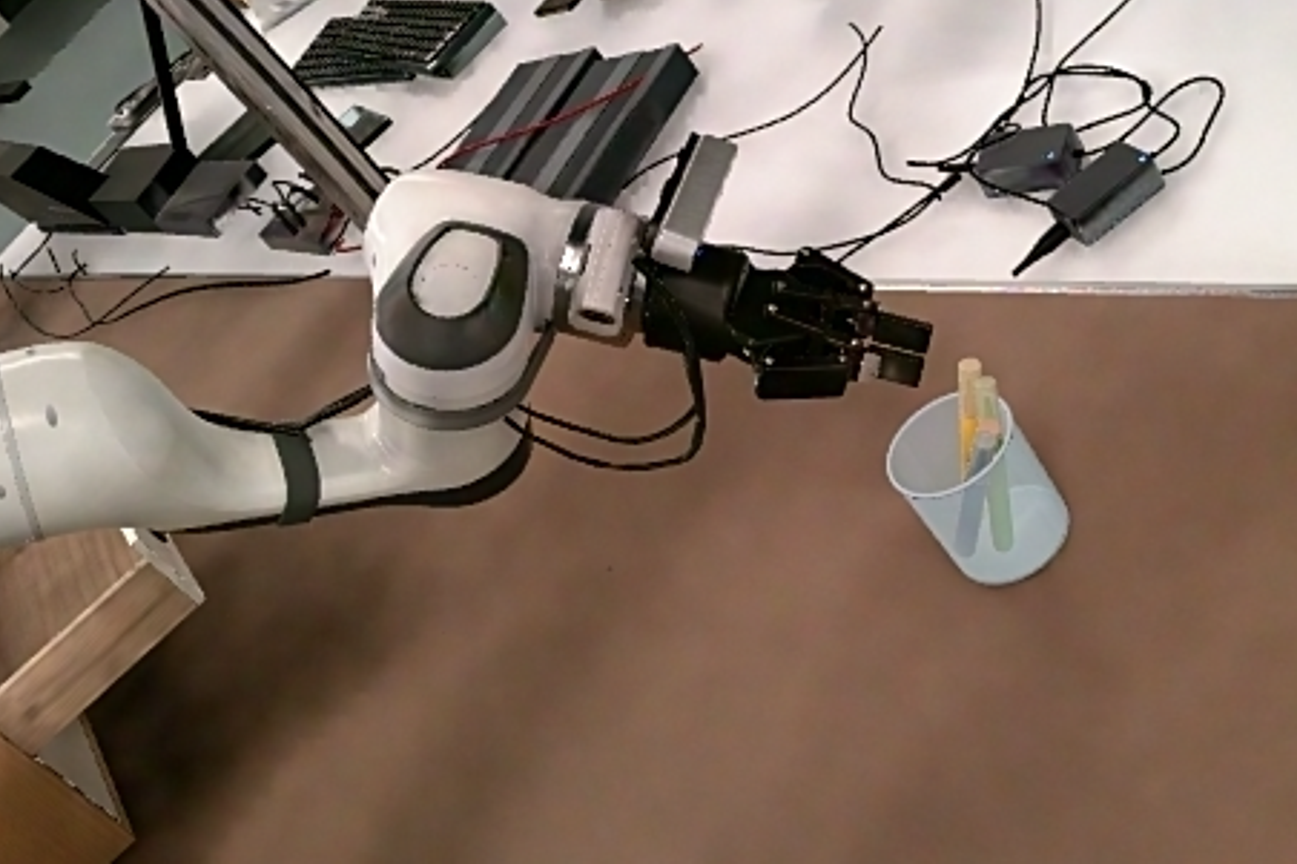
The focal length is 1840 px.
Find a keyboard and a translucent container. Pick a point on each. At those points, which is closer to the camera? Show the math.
Keyboard: pixel (437, 50), depth ≈ 226.2 cm
Translucent container: pixel (1005, 538), depth ≈ 117.8 cm
Comparison: 117.8 < 226.2
Closer to the camera: translucent container
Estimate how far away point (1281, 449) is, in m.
1.167
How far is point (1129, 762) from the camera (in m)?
1.061
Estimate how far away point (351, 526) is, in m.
1.673
